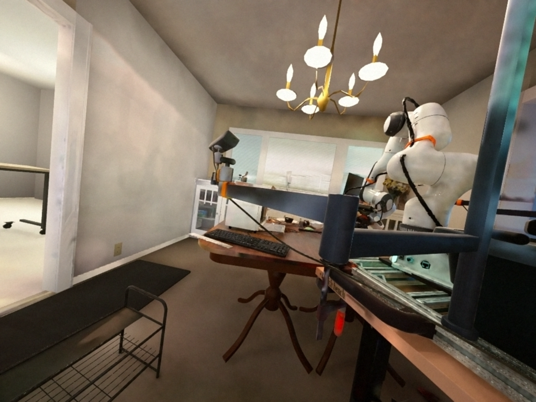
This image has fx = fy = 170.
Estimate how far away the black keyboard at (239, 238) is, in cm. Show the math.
Actual size ≈ 45.0 cm
Edges: (208, 231), (288, 251)
Size in pixels = sqrt((288 - 208)^2 + (251 - 231)^2) = 82 px
Depth = focal length * actual size / size in pixels = 170 * 45.0 / 82 = 93.3 cm
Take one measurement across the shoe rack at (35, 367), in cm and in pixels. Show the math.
Actual size ≈ 34.6 cm
Edges: (70, 333), (114, 399)
Size in pixels = sqrt((114 - 70)^2 + (399 - 333)^2) = 79 px
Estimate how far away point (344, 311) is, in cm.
51.1
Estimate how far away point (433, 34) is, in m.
1.451
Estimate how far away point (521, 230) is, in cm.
148.5
